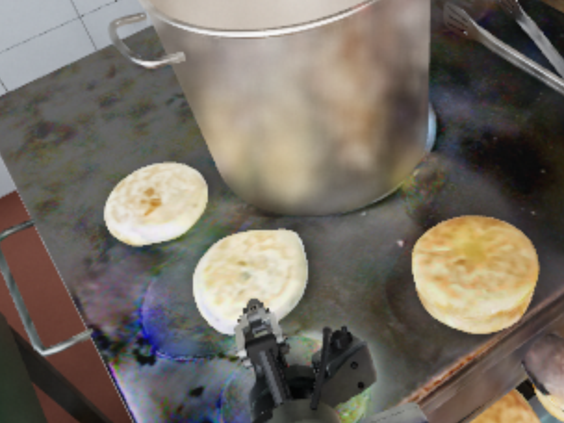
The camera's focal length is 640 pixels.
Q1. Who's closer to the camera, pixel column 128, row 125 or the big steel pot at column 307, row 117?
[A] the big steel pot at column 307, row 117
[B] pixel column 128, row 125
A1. [A]

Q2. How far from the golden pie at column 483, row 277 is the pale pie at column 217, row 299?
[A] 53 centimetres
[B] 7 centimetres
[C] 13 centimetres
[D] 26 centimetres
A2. [D]

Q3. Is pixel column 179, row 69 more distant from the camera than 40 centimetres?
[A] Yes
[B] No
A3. [A]

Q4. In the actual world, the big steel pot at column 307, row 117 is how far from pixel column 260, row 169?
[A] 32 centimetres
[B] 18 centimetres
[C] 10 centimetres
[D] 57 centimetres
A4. [C]

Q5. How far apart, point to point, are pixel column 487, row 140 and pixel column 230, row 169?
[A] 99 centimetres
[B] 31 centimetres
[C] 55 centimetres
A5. [B]

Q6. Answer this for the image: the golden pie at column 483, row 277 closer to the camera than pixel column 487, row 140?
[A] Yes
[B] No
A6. [A]

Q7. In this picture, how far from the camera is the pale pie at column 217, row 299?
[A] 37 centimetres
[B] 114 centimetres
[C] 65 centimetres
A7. [C]

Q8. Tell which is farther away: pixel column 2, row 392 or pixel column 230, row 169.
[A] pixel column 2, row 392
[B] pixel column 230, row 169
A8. [A]

